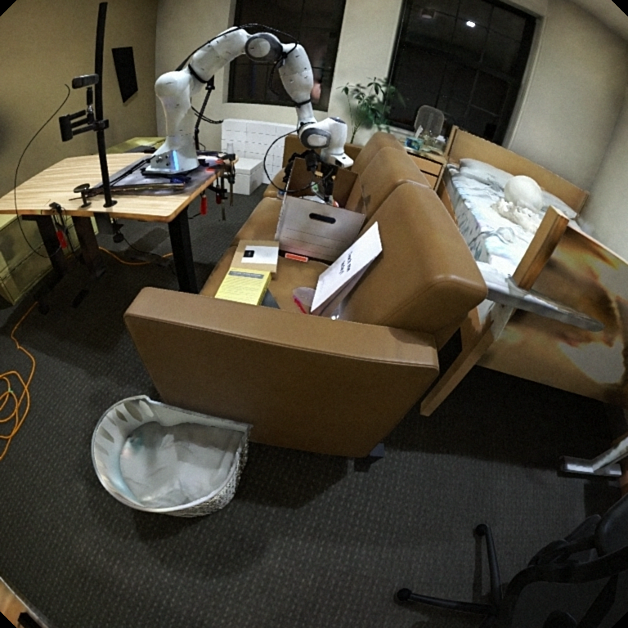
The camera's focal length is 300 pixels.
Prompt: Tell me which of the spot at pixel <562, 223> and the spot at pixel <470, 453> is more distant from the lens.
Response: the spot at pixel <470, 453>

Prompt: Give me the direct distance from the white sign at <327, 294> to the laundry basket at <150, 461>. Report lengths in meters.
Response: about 0.791 m

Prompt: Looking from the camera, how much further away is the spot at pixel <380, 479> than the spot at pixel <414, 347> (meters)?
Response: about 0.438 m

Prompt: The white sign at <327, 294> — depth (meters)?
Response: about 0.903 m

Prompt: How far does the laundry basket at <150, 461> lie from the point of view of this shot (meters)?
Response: about 0.780 m

